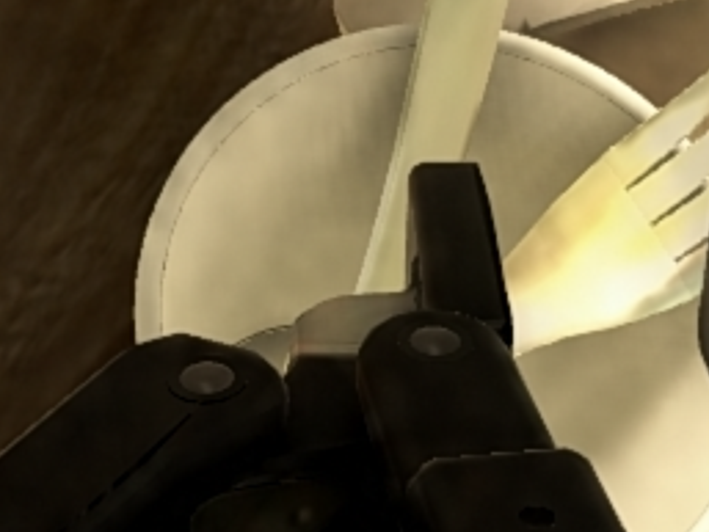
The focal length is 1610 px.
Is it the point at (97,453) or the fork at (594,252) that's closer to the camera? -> the point at (97,453)
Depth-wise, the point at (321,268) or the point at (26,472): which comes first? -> the point at (26,472)
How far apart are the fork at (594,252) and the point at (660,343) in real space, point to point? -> ~21 millimetres
